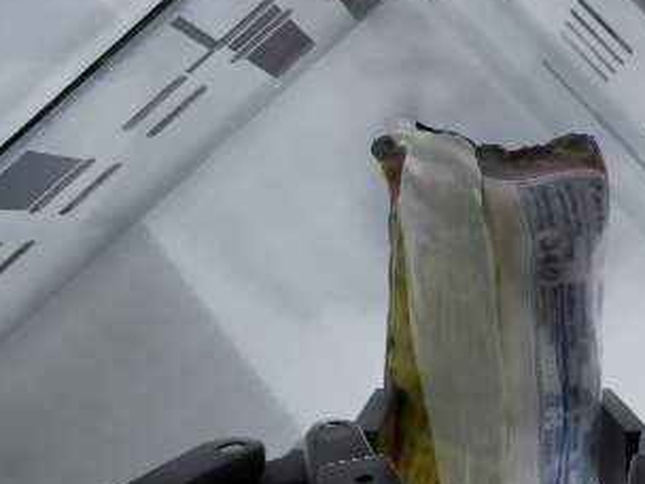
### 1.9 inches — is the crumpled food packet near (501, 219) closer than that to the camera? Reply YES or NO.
NO

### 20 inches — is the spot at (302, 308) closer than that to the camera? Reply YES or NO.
YES

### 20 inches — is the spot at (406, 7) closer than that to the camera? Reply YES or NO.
YES

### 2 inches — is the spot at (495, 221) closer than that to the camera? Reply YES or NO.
NO

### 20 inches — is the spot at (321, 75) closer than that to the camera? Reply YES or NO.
YES

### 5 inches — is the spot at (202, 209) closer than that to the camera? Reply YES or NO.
NO

